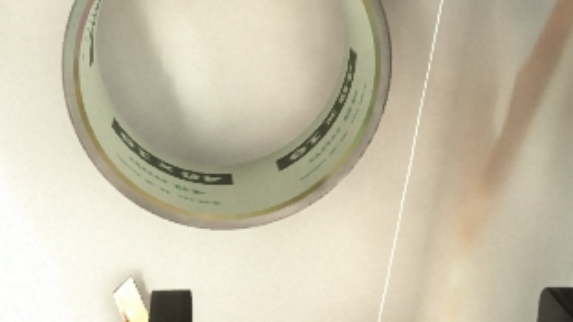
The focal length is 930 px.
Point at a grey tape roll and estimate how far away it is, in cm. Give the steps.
Location: (293, 189)
Edge pixels: (62, 63), (391, 63)
Size in the image = 391 − 62 = 329 px
Physical size ≈ 8.2 cm
Distance = focal length × physical size / size in the image = 930 × 8.2 / 329 = 23.2 cm
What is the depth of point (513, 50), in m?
0.244
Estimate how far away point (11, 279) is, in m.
0.297
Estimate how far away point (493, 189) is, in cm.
25.0
